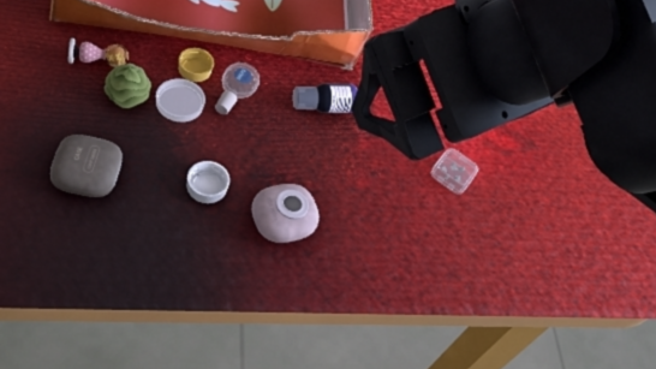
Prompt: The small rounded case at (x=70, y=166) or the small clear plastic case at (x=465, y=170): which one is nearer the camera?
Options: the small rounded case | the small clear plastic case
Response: the small rounded case

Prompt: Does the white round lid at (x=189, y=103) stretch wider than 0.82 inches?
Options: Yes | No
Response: Yes

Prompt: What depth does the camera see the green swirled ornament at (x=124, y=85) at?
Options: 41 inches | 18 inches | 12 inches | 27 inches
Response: 27 inches

